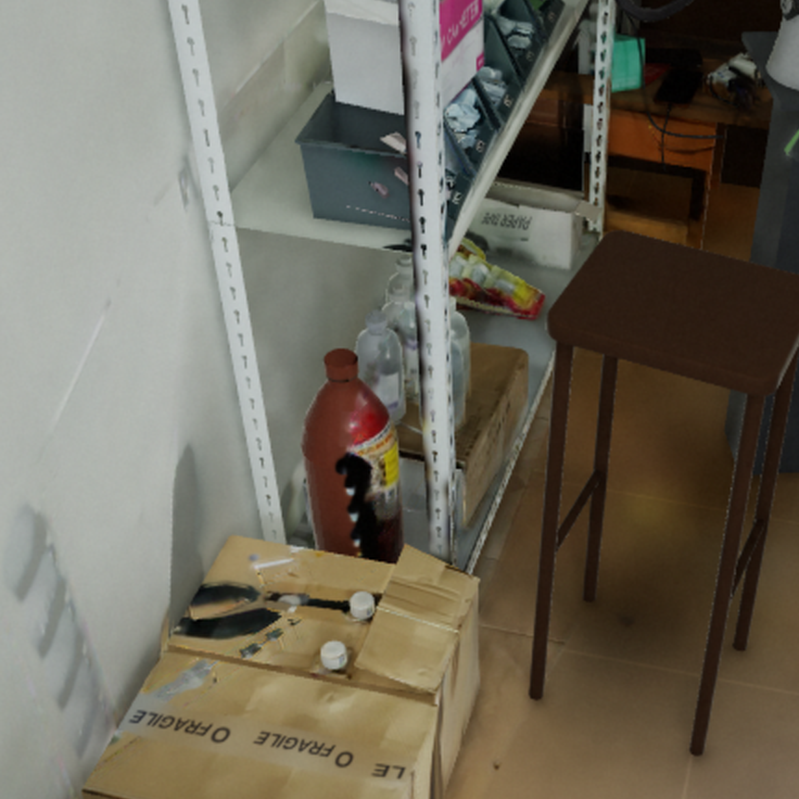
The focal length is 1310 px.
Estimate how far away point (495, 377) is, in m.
2.324
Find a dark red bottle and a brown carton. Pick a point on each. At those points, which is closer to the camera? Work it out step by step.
Dark red bottle: pixel (343, 469), depth ≈ 190.7 cm
Brown carton: pixel (481, 440), depth ≈ 221.2 cm
Compare the depths: 190.7 < 221.2
Closer: dark red bottle
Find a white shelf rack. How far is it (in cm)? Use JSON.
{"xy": [282, 173], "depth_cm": 178.2}
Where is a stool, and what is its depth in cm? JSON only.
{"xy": [709, 316], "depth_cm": 162.3}
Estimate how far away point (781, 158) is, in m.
2.078
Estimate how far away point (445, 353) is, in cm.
176.5
